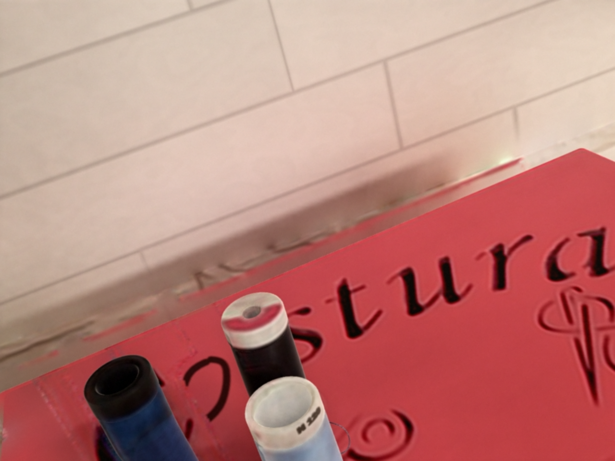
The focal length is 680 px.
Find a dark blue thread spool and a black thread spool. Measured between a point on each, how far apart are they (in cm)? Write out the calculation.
Dark blue thread spool: at (137, 401), depth ~ 17.8 cm
Black thread spool: at (253, 322), depth ~ 18.7 cm
Difference across the image ~ 3.6 cm
Depth difference = 18.7 - 17.8 = 0.9 cm
Distance = sqrt(difference across the image**2 + depth difference**2) = sqrt(3.6**2 + 0.9**2) = 3.7 cm
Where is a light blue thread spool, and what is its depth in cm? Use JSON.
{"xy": [278, 431], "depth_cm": 15.3}
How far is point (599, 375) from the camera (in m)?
0.215
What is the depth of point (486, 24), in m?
0.385
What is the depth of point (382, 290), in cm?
28.1
